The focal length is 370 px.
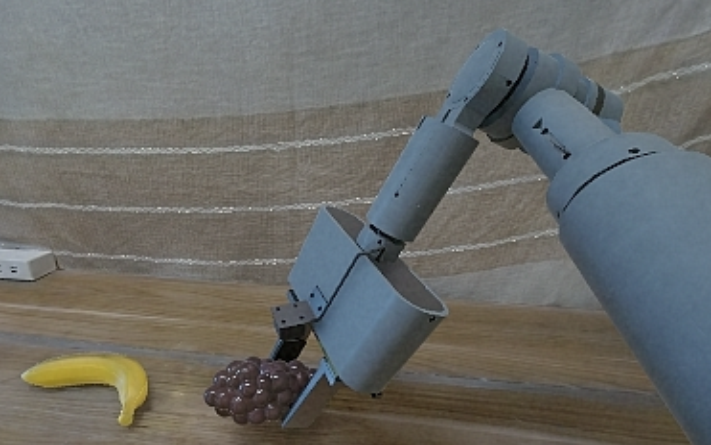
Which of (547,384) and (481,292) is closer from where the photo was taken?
(547,384)

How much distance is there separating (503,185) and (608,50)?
221 millimetres

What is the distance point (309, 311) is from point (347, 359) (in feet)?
0.20

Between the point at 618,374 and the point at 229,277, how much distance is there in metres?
0.64

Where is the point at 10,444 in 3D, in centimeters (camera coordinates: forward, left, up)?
(27.5, 35.8, -22.9)

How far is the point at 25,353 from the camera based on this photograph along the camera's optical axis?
1.344ft

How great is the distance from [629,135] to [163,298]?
670 mm

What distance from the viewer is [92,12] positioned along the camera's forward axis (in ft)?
1.91

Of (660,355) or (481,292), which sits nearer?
(660,355)

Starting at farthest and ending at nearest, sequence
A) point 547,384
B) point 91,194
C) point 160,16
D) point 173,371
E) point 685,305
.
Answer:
1. point 91,194
2. point 160,16
3. point 547,384
4. point 173,371
5. point 685,305

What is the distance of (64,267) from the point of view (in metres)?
0.69

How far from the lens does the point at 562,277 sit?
2.521ft

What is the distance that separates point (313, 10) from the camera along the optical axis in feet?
2.05

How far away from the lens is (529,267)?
76.8 centimetres

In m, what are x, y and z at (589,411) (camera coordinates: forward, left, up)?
(0.468, -0.264, -0.235)

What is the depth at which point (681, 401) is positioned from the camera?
0.371ft

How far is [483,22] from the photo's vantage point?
0.66m
